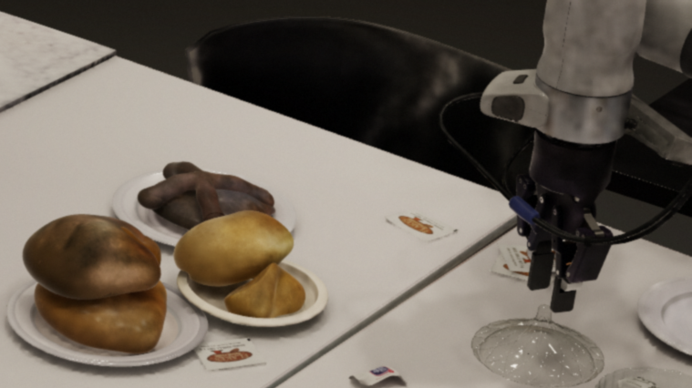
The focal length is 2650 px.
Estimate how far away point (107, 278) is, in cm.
243.0
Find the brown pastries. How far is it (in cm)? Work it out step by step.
Location: (91, 251)
Edge pixels: (22, 256), (161, 256)
Apparent size = 161 - 22 = 139 px
True size: about 12.9 cm
Depth = focal length * true size / apparent size = 2650 * 12.9 / 139 = 245.9 cm
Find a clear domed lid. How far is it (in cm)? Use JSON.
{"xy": [549, 345], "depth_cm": 249.1}
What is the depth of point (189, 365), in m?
2.448
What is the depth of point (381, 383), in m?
2.452
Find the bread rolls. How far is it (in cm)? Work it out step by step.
Location: (222, 256)
Edge pixels: (176, 265), (289, 231)
Apparent size = sqrt((289 - 176)^2 + (265 - 231)^2) = 118 px
True size: about 11.4 cm
Depth = focal length * true size / apparent size = 2650 * 11.4 / 118 = 256.0 cm
